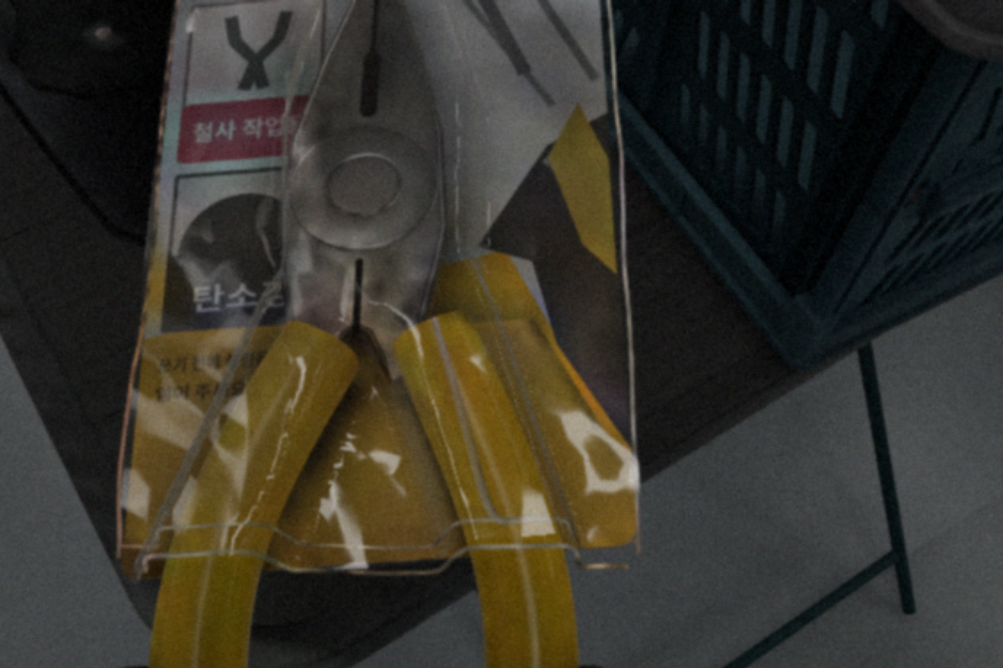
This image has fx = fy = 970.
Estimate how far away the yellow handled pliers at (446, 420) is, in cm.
13.3
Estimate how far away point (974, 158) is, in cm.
23.3
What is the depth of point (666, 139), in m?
0.31
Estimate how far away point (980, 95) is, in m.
0.21
